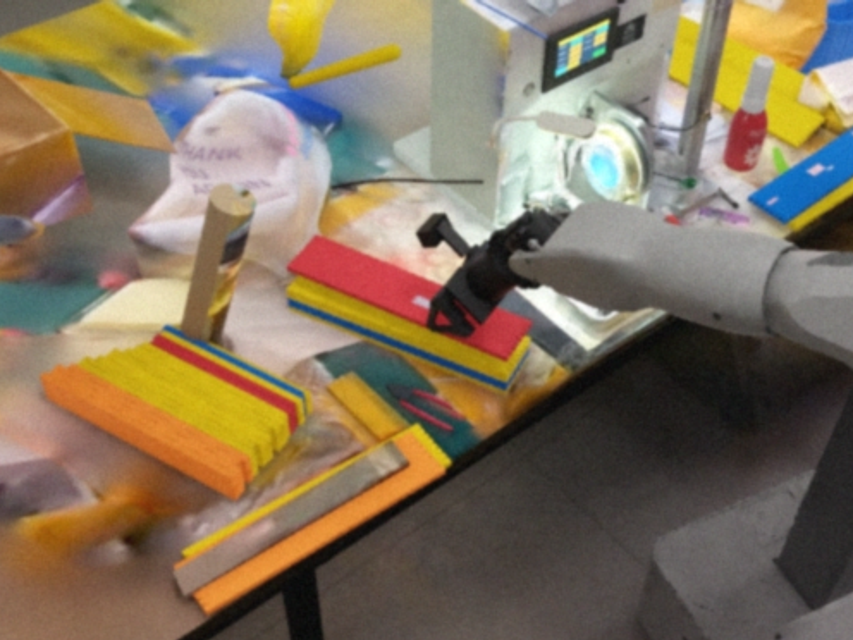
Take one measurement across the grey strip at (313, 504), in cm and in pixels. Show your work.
Actual span ≈ 31.0 cm
Opposite edges: (179, 585), (400, 452)
Apparent span = √((400 − 179)² + (585 − 452)²) = 258 px
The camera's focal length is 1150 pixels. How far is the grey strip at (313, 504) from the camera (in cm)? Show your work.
Distance = focal length × actual span ÷ apparent span = 1150 × 31.0 ÷ 258 = 138.2 cm
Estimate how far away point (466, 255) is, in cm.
149.7
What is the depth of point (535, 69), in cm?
156.3
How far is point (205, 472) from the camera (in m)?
1.394
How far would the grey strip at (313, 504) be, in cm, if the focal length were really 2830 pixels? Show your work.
Distance = focal length × actual span ÷ apparent span = 2830 × 31.0 ÷ 258 = 340.0 cm
